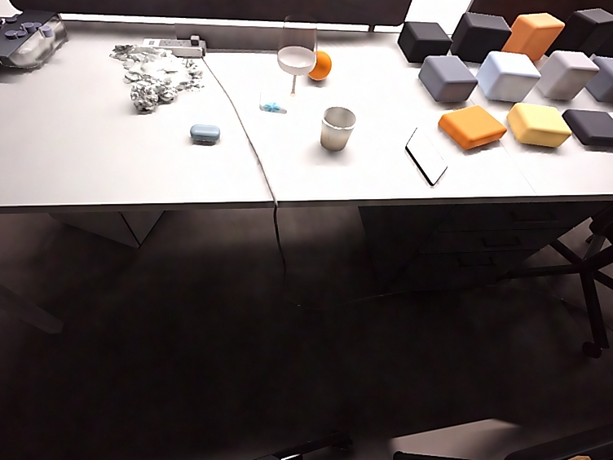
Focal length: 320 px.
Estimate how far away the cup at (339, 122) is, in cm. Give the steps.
True size: about 9.8 cm
Edge pixels: (338, 150), (340, 105)
Apparent size = sqrt((340 - 338)^2 + (150 - 105)^2) = 45 px
Distance = focal length * true size / apparent size = 320 * 9.8 / 45 = 69.7 cm
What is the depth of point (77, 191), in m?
0.597
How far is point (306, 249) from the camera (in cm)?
141.2
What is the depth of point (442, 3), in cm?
125.8
